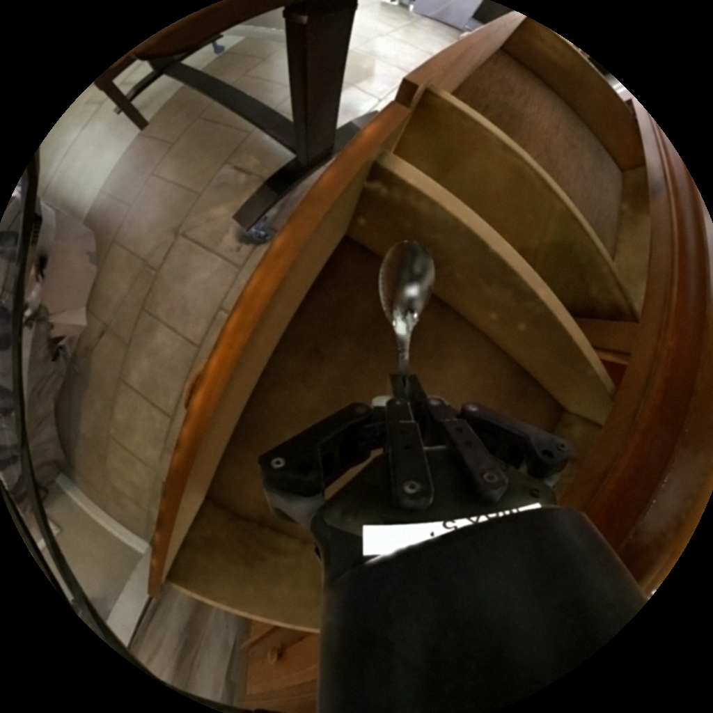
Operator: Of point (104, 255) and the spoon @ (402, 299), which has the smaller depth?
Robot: The spoon @ (402, 299).
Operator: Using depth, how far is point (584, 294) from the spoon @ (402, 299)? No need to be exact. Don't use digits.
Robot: Twenty-one centimetres.
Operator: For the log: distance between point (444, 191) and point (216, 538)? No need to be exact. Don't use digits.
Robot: Thirty-four centimetres.
